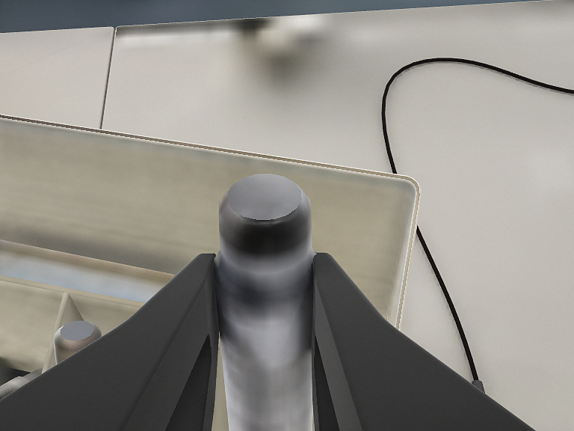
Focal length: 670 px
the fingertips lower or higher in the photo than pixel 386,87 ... lower
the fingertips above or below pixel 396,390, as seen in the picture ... above
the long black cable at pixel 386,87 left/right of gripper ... right
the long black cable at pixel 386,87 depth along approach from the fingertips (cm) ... 31.6
